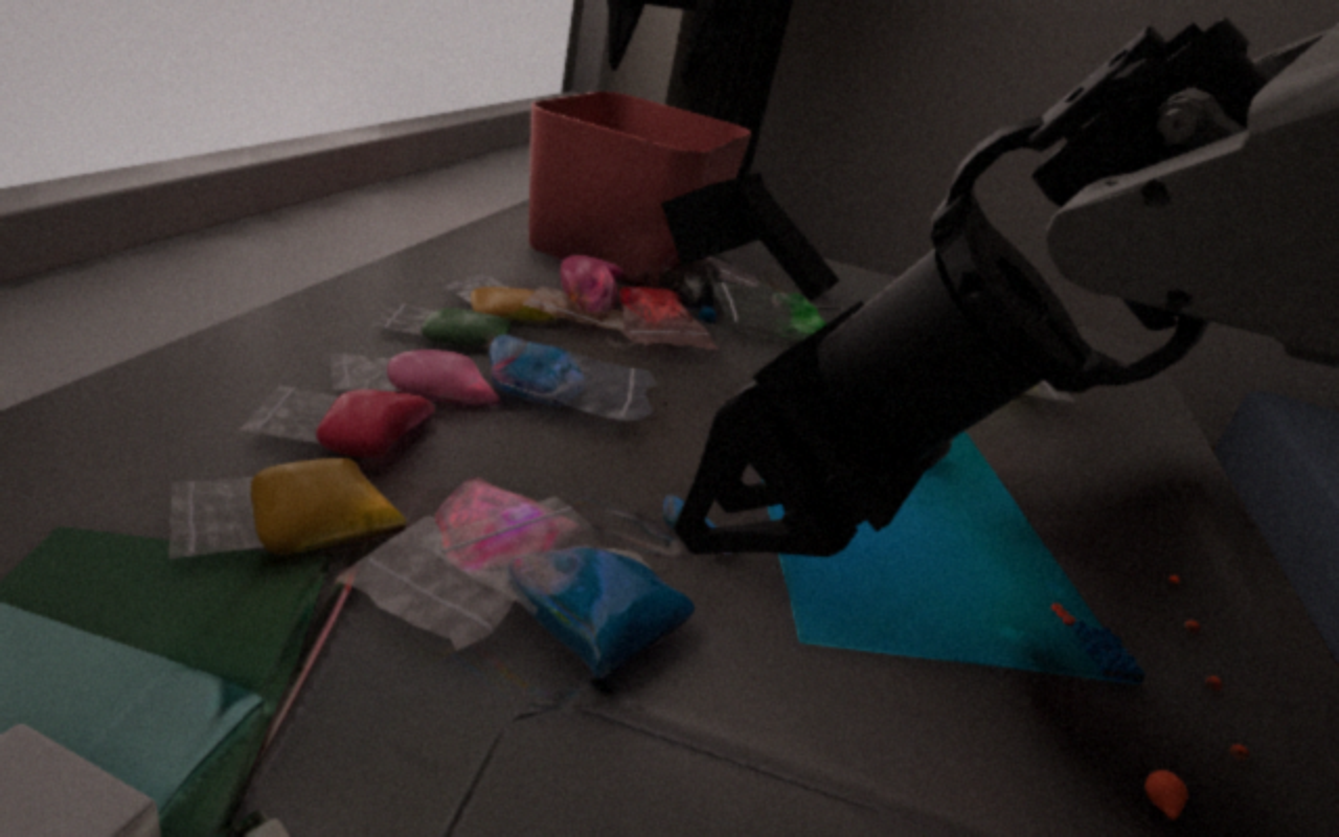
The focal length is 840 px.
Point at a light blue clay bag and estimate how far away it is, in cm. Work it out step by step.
Pixel: (534, 381)
Edge pixels: (489, 360), (646, 398)
Size in the image = sqrt((646 - 489)**2 + (398 - 360)**2) = 162 px
Real size ~ 8.8 cm
Distance from the camera = focal length * real size / size in the image = 840 * 8.8 / 162 = 45.6 cm
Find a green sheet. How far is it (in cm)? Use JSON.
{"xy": [95, 572], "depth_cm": 29.3}
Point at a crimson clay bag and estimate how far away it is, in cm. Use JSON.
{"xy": [358, 425], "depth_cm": 37.9}
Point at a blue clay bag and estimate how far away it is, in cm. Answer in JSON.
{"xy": [611, 628], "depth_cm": 29.6}
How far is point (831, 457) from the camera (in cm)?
27.5
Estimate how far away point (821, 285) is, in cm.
30.5
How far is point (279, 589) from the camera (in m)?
0.304
